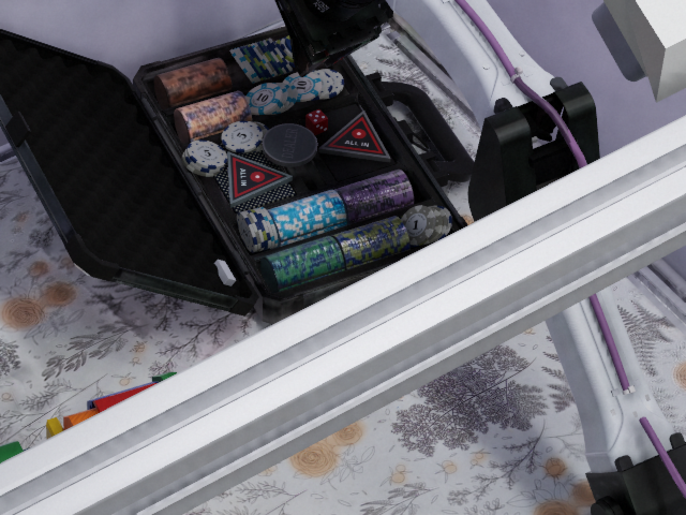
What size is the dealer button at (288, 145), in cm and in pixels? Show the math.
Actual size ~ 5.3 cm
Endpoints: (261, 145), (317, 145)
Apparent size = 317 - 261 = 56 px
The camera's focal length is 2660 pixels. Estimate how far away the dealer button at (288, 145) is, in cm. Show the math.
Distance from the camera = focal length * actual size / apparent size = 2660 * 5.3 / 56 = 251.8 cm
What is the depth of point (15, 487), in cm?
107.2
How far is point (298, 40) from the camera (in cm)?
237.6
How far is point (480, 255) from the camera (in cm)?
118.0
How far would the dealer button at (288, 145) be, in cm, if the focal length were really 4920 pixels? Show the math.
Distance from the camera = focal length * actual size / apparent size = 4920 * 5.3 / 56 = 465.6 cm
